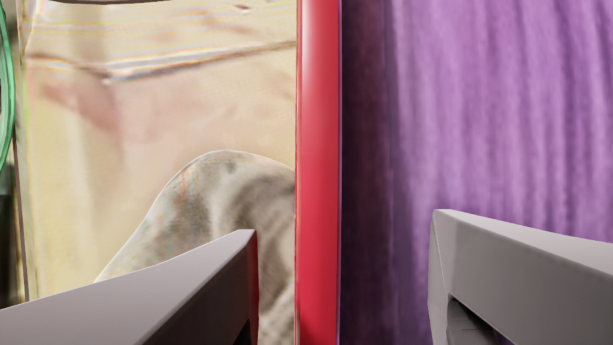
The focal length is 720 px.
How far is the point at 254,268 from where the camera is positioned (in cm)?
9.9

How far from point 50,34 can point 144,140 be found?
72 millimetres

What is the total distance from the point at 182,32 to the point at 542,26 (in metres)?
0.248

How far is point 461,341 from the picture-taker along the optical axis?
0.296 feet

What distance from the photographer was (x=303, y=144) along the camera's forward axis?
0.295 ft

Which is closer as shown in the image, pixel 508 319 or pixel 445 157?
pixel 508 319

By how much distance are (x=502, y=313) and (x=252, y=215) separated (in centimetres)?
20.7

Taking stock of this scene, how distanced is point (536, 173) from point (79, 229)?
8.61 inches

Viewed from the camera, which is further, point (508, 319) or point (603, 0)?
point (603, 0)

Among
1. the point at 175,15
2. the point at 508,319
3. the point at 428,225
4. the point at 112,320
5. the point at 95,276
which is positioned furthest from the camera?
the point at 175,15

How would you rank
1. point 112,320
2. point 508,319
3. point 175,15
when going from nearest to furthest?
1. point 112,320
2. point 508,319
3. point 175,15

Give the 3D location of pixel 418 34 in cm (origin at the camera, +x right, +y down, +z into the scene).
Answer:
(1.7, -2.1, 10.8)

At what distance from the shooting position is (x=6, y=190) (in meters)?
0.375

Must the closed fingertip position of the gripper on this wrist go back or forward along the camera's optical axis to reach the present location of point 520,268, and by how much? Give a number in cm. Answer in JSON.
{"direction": "back", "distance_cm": 4.2}

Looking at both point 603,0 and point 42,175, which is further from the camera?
point 42,175

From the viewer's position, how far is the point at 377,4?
0.110 metres

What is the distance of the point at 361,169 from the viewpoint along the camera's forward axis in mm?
105

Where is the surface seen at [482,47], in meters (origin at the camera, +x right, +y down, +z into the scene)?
(0.027, -0.019, 0.109)

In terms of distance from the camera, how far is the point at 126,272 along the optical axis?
0.228 meters

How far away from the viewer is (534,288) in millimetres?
61

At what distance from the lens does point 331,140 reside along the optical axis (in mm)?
90

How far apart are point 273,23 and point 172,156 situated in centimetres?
8.4

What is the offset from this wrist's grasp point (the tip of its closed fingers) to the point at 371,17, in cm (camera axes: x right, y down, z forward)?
(0.4, -3.6, 0.3)

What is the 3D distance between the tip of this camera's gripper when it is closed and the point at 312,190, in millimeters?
20

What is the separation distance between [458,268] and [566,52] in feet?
0.144

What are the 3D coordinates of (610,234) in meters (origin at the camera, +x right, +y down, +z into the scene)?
(0.045, 0.009, 0.106)

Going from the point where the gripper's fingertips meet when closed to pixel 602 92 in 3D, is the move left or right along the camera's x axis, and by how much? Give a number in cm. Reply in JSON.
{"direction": "right", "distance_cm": 3.9}
